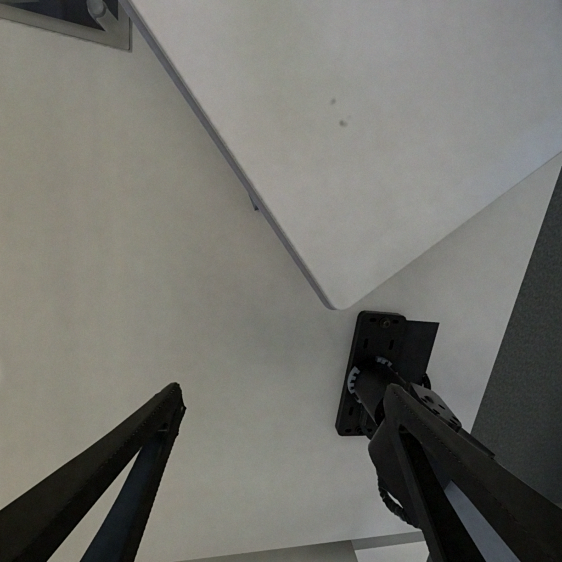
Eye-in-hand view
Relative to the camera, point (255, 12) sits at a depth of 10.4 cm.
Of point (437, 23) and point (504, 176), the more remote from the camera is point (504, 176).
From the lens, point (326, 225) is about 13.0 cm away.
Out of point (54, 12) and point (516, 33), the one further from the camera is point (54, 12).
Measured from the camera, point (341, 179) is 12.6 cm away.
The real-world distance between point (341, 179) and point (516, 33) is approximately 13.9 cm.
